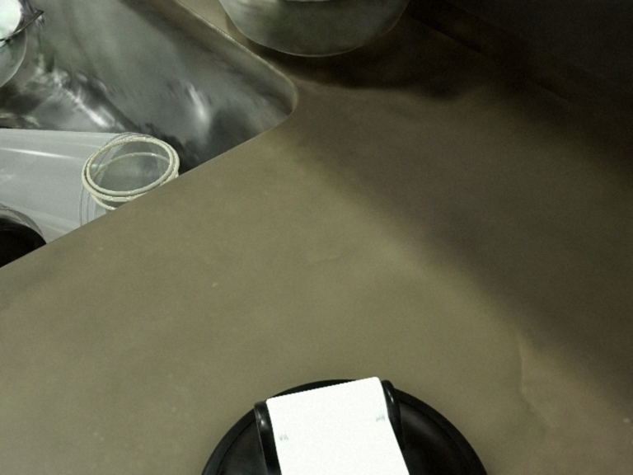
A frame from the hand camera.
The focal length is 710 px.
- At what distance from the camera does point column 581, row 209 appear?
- 13.0 inches
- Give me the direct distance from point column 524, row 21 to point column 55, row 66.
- 20.0 inches
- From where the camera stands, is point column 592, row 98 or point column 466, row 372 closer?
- point column 466, row 372
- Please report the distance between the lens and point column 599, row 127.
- 14.6 inches
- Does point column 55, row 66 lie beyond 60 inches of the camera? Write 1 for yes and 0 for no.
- 0
